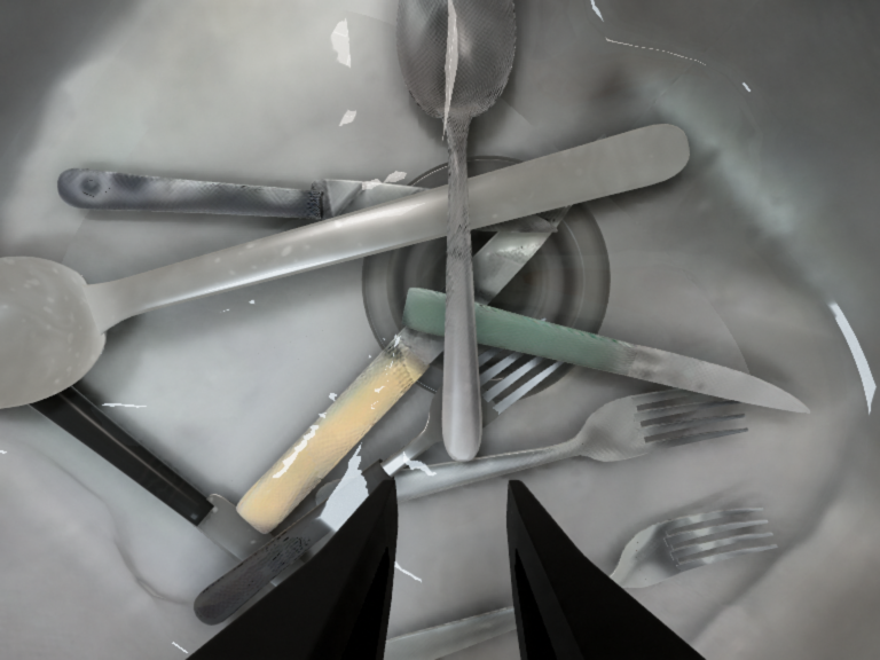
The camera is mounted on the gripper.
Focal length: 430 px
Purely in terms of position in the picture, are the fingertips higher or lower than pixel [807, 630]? higher
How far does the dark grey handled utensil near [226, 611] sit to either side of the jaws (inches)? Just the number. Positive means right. -3.5
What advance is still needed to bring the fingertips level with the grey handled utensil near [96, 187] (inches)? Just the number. 3.3
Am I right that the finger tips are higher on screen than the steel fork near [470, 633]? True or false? true
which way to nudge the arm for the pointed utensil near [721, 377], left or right right
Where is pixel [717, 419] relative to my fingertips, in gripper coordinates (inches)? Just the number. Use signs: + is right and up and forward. 4.0, -0.6, 2.3
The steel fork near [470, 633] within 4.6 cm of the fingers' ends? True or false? false
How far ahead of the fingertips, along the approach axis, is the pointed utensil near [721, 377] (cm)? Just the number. 5.8
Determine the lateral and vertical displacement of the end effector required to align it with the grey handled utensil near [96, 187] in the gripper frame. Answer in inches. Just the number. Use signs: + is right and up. -5.2, 2.6
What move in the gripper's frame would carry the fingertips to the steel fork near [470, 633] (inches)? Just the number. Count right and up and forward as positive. 0.3, -4.2, 1.4
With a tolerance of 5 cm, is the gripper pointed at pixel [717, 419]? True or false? false
